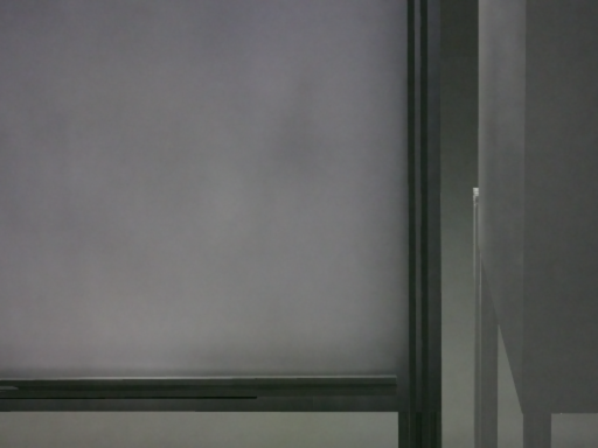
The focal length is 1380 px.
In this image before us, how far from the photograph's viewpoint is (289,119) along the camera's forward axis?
2.047 metres

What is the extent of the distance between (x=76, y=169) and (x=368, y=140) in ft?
1.459

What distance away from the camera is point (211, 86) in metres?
2.044

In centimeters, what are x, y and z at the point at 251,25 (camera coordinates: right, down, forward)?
(-6.9, -29.2, 201.9)

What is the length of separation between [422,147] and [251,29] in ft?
1.002

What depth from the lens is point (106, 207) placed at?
2098mm

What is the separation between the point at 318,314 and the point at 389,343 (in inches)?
4.66

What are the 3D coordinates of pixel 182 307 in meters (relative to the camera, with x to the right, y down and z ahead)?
(-0.179, 0.129, 2.126)

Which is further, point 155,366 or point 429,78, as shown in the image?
point 155,366

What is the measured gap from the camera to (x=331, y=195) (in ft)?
6.784

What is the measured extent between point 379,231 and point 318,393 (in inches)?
10.75

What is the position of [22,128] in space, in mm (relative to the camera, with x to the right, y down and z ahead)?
(-417, -144, 2079)

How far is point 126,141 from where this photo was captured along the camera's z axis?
2.072m

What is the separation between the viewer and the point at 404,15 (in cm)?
200.1

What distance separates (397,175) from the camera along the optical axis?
205.4 cm

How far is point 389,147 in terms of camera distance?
204.5 cm

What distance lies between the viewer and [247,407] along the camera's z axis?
7.071 ft

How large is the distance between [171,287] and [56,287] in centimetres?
17.9

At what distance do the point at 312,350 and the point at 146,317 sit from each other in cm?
26.2
